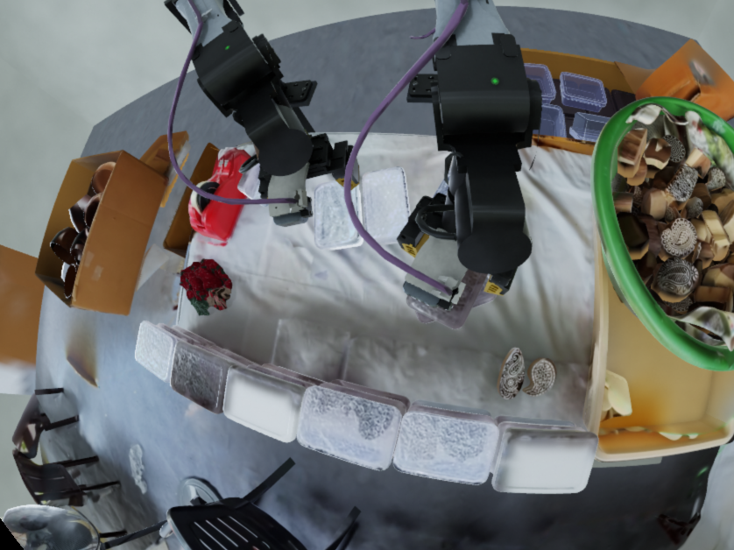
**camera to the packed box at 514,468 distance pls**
about 32.8 centimetres

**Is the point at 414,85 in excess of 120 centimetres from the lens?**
no

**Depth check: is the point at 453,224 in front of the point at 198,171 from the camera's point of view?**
yes

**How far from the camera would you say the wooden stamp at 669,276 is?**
about 26.2 centimetres

